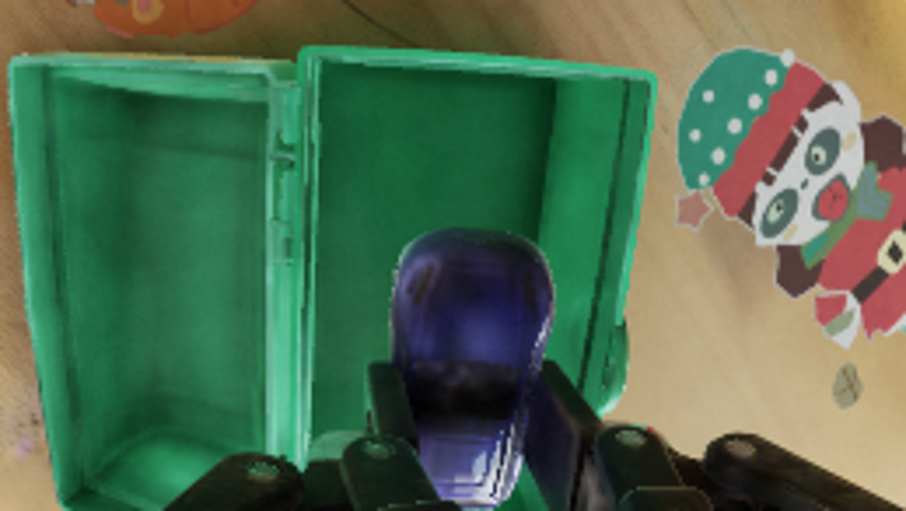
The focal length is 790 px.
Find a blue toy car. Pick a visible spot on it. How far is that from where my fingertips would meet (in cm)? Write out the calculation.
Where the fingertips would meet: at (459, 400), depth ~ 17.0 cm
Blue toy car: at (477, 383), depth ~ 15.5 cm
Forward = object depth - fingertip depth = 15.5 - 17.0 = -1.5 cm
Right of the fingertips ~ 0.1 cm
Down from the fingertips ~ -0.6 cm
Distance = sqrt(forward**2 + right**2 + down**2) = sqrt((-1.5)**2 + 0.1**2 + (-0.6)**2) = 1.6 cm
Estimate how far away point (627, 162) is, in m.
0.169
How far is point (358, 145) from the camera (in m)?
0.218
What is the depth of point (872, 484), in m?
0.279
